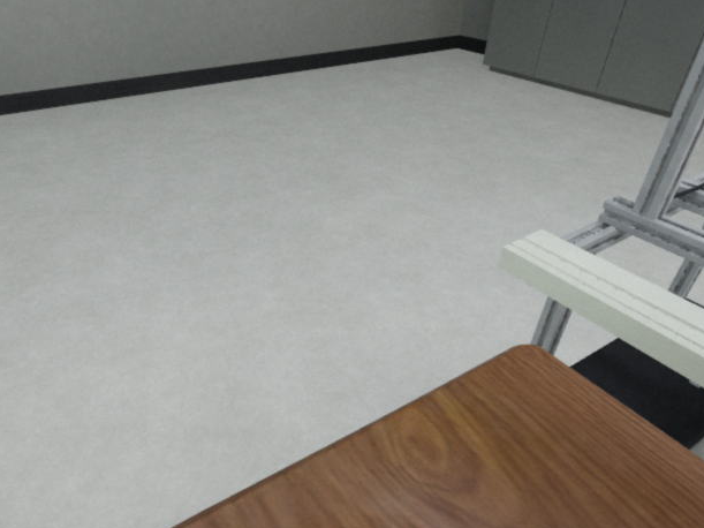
[request] Find the distance between the spot at pixel (664, 498) and the spot at pixel (675, 150). (Unit: inches) Roughly is fine. Use a full sentence.
[reply] The vector from the spot at pixel (664, 498) to the spot at pixel (675, 150) has a length of 11 inches.
[request] What is the depth value of the spot at pixel (605, 241) in inches? Roughly is fine. Use a full sentence.
[reply] The z-distance from the camera to the spot at pixel (605, 241) is 19 inches.
[request] Which of the spot at pixel (664, 498) and the spot at pixel (659, 164) is the camera farther from? Use a full sentence.
[reply] For the spot at pixel (664, 498) versus the spot at pixel (659, 164), the deeper object is the spot at pixel (659, 164).
